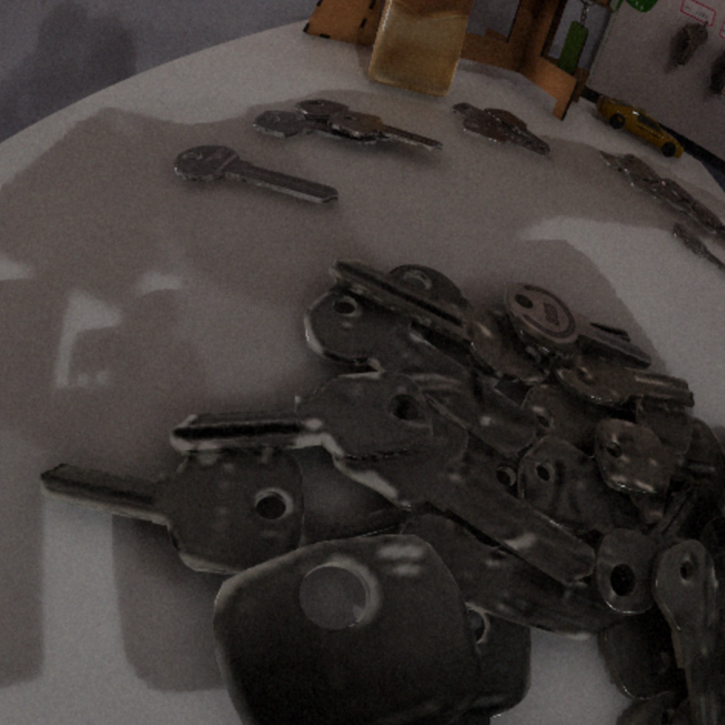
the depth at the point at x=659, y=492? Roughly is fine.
Roughly 0.08 m from the viewpoint.
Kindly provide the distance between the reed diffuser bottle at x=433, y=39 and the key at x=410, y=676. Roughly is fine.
Somewhere around 0.25 m.
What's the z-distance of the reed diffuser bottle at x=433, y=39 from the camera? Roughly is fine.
0.18 m, roughly.
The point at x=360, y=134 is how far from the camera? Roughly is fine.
Around 0.15 m.
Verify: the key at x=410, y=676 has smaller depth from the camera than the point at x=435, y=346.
yes
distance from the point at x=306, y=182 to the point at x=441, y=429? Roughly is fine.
The distance is about 0.09 m.
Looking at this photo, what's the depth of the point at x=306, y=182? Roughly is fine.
Its depth is about 0.13 m.
